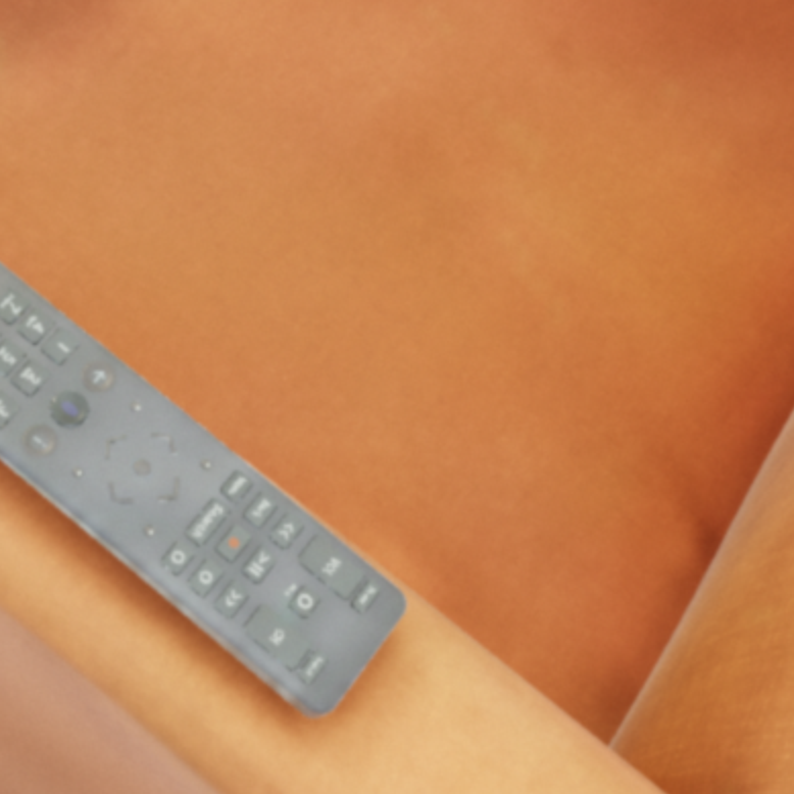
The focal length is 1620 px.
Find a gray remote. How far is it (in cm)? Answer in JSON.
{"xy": [215, 525], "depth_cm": 45.8}
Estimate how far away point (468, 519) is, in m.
0.704
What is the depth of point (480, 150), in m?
0.794
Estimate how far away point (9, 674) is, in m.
0.558
